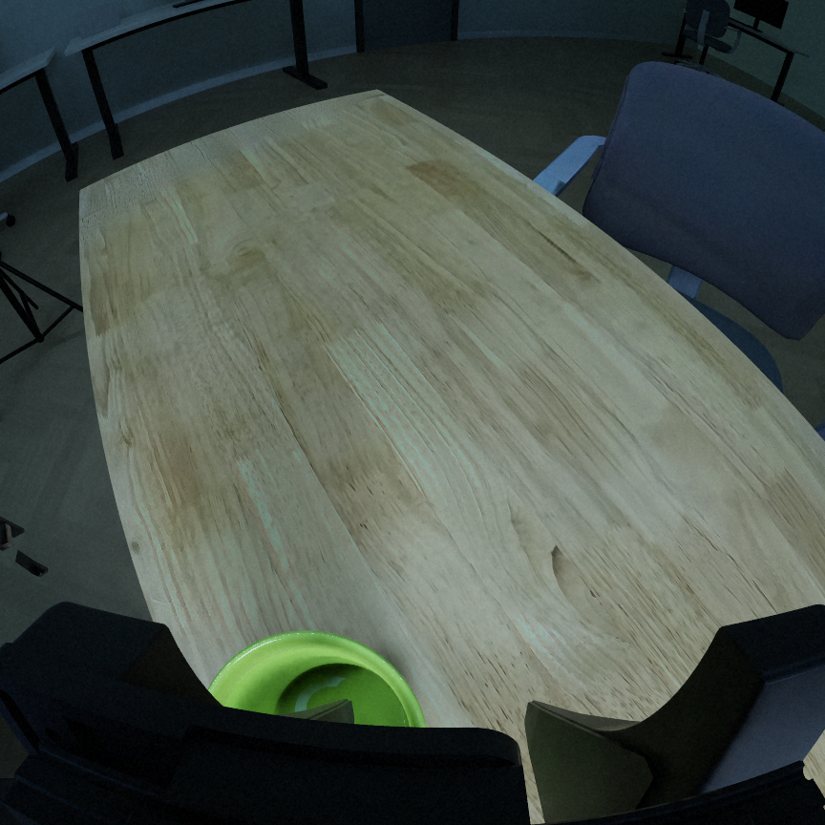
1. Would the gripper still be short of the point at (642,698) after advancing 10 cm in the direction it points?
No
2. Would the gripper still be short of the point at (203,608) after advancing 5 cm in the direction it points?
Yes
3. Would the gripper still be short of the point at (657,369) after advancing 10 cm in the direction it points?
Yes
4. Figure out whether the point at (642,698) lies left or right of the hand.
right
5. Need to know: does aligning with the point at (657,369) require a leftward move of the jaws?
No
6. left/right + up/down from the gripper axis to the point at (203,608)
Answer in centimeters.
13.9 left, then 4.9 down
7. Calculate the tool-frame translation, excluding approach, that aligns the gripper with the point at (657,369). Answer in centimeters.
17.7 right, then 7.1 up
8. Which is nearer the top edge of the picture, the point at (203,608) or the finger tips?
The point at (203,608)
